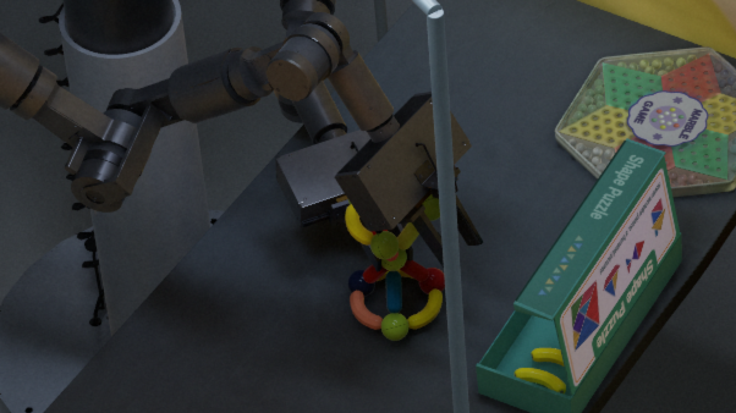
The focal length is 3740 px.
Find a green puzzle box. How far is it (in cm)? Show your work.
Location: (622, 246)
Edge pixels: (515, 406), (668, 174)
Apparent span = sqrt((668 - 515)**2 + (406 - 174)**2) = 278 px
Actual span ~ 34.3 cm
Depth = focal length * actual span / apparent span = 3740 * 34.3 / 278 = 461.4 cm
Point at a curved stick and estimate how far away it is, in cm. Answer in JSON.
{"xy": [416, 323], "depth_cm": 460.4}
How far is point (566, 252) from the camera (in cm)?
444.8
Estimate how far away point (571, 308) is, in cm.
441.6
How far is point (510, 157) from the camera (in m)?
4.828
